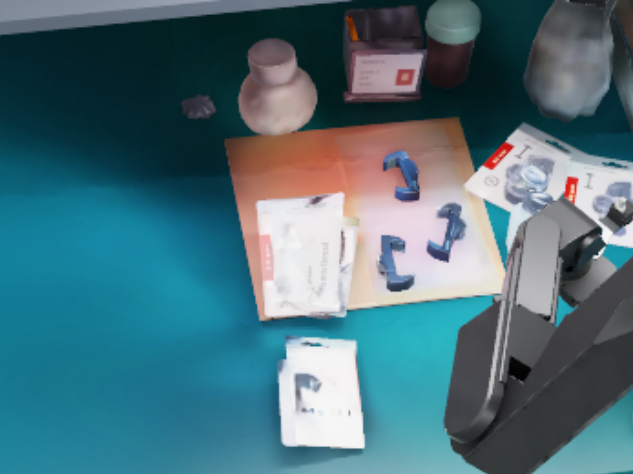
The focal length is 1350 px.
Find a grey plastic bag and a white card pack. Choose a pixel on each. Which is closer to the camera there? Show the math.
Grey plastic bag: pixel (559, 62), depth: about 197.9 cm
White card pack: pixel (325, 381), depth: about 178.2 cm
Comparison: 178.2 < 197.9
Closer to the camera: white card pack
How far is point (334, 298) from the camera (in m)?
1.838
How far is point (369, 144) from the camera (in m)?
2.050
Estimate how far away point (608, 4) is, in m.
1.903
